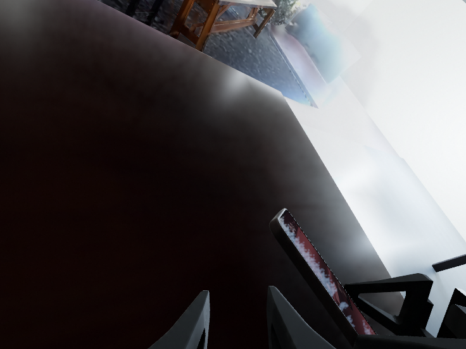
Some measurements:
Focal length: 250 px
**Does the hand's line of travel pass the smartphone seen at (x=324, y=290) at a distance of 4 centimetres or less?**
no

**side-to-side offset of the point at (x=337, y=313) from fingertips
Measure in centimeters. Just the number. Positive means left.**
-7.3

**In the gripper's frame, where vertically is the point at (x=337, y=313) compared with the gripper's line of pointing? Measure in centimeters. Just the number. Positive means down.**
6.4

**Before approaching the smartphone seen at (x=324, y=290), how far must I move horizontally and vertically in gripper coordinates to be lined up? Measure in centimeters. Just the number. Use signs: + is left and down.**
-6.4, 4.9

